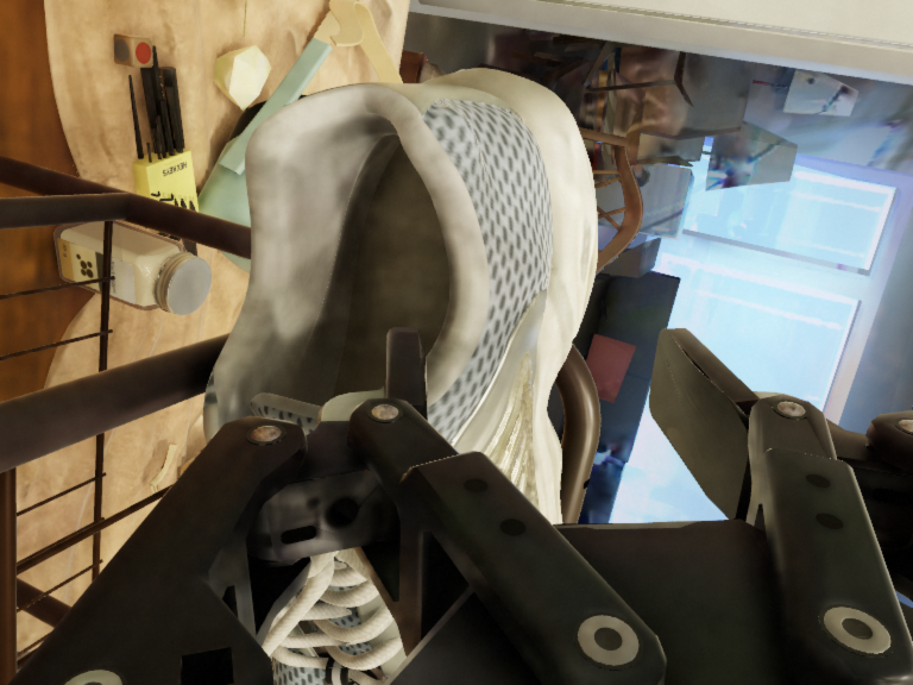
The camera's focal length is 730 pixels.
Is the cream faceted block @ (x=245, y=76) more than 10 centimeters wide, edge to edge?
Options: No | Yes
No
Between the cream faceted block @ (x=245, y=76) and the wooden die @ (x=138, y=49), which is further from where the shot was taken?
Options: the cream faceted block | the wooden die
the cream faceted block
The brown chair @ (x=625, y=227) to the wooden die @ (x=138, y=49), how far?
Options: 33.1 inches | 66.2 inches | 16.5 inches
66.2 inches
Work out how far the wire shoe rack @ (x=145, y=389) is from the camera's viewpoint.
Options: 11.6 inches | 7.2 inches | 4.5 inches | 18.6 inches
7.2 inches
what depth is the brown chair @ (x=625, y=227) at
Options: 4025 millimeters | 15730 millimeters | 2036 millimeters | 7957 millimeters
2036 millimeters
